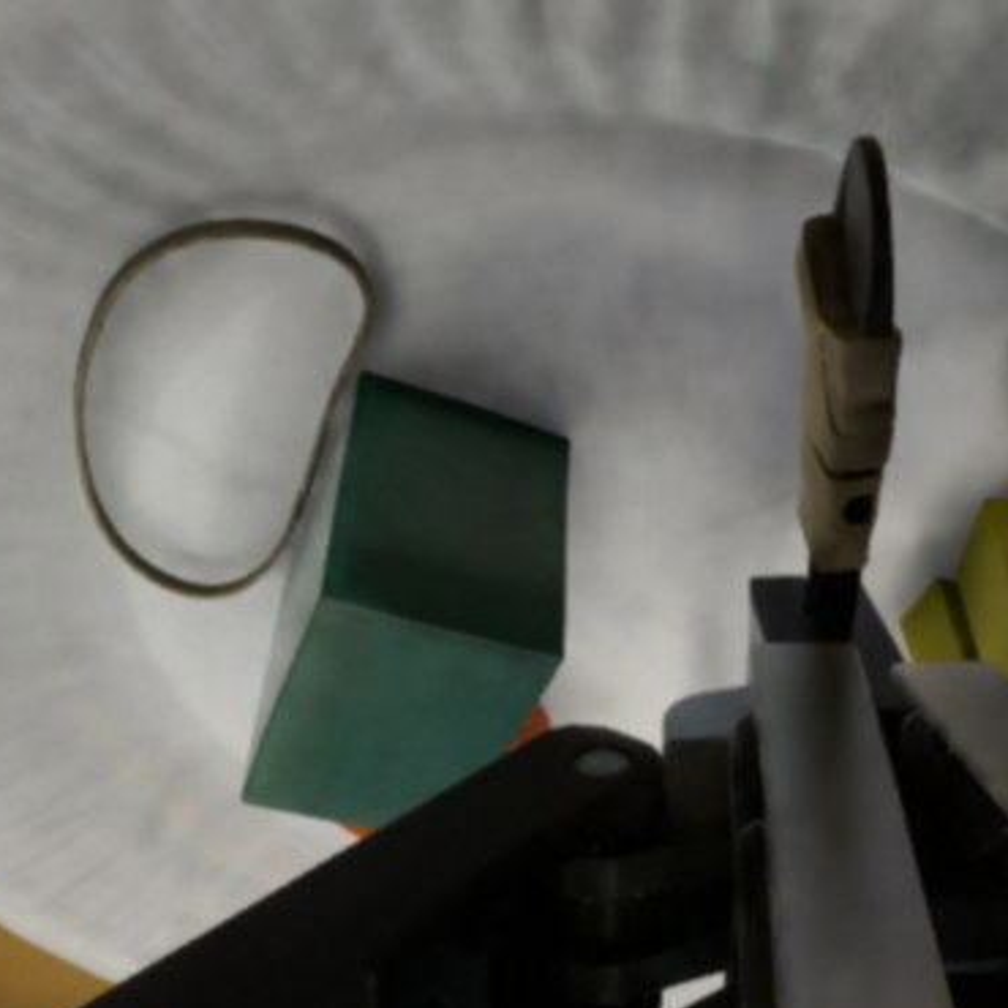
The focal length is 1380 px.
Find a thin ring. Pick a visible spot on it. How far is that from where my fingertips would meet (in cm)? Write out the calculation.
Where the fingertips would meet: at (798, 654), depth: about 17.3 cm
Thin ring: at (110, 295), depth: about 15.3 cm
Forward = object depth - fingertip depth = 15.3 - 17.3 = -2.0 cm
Right of the fingertips: about -7.9 cm
Down from the fingertips: about -4.2 cm
Straight-line distance = sqrt(forward^2 + right^2 + down^2) = sqrt((-2.0)^2 + (-7.9)^2 + (-4.2)^2) = 9.2 cm
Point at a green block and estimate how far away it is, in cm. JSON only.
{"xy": [410, 502], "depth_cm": 15.5}
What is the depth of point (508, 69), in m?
0.130
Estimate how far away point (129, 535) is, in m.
0.188
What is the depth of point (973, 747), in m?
0.107
